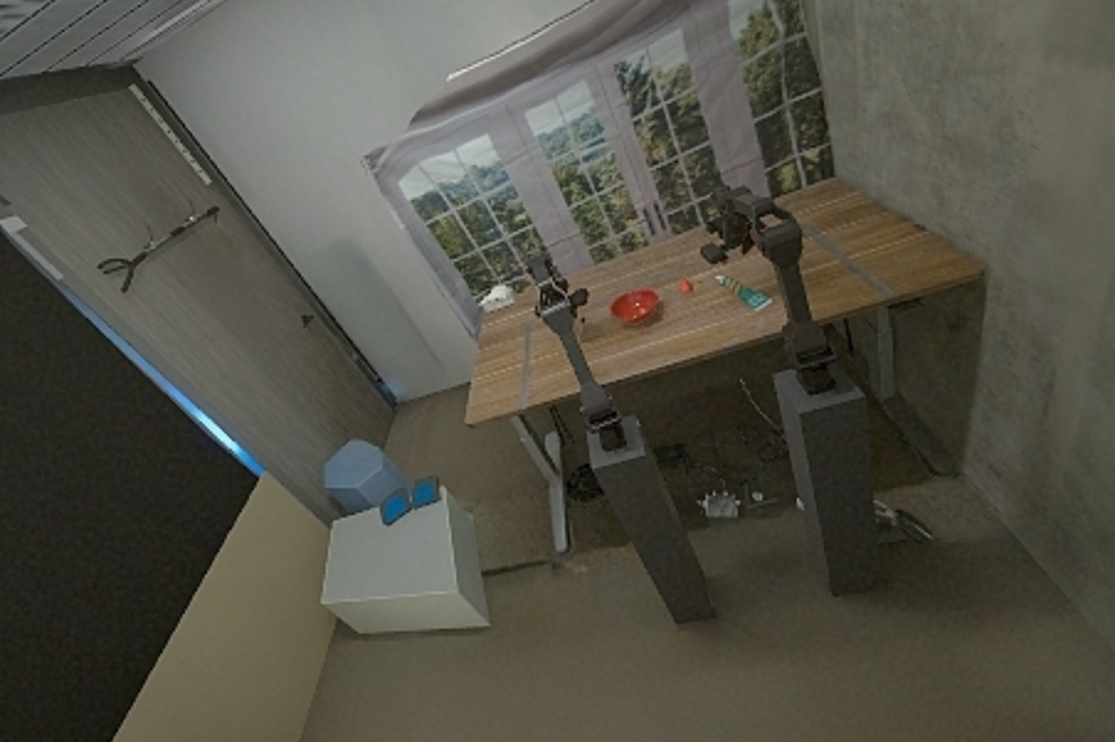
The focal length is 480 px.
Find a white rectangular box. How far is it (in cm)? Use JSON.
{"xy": [432, 578], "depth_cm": 186.9}
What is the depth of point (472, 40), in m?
2.174
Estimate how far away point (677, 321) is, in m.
1.536
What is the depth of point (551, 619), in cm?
183.5
